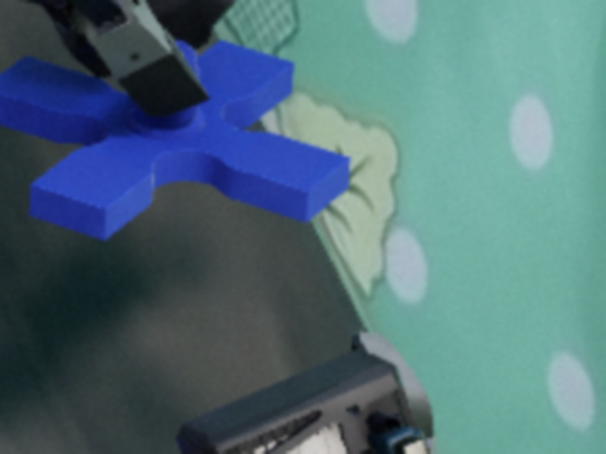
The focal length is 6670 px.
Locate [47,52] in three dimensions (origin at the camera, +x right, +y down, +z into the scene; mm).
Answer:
(-94, -64, 2449)

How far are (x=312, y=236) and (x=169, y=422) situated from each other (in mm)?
113

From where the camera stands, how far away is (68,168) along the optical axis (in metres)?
2.251

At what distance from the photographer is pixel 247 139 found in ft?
7.471

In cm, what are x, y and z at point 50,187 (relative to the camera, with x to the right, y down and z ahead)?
(-8.5, -1.3, 223.9)

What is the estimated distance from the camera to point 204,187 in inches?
96.72

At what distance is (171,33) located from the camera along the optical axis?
2286mm

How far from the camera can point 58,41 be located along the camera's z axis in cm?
245.4

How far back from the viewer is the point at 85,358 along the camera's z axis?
2392 millimetres

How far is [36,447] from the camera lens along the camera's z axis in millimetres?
2363

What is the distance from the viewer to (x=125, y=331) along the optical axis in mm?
2407

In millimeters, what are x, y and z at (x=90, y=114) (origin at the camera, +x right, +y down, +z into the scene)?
(-73, -38, 2286)

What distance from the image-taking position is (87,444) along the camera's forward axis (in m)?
2.375
